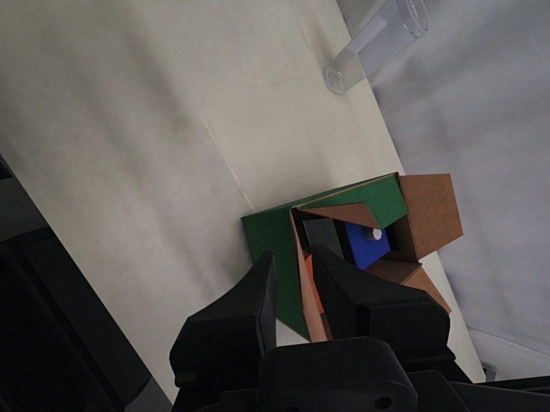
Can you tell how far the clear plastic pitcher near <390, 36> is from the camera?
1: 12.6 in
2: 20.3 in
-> 1: 12.6 in
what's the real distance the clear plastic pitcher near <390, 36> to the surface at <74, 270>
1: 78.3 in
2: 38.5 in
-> 2: 38.5 in
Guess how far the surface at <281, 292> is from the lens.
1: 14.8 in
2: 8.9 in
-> 2: 8.9 in
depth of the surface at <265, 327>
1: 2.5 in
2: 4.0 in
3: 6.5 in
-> 1: 2.5 in
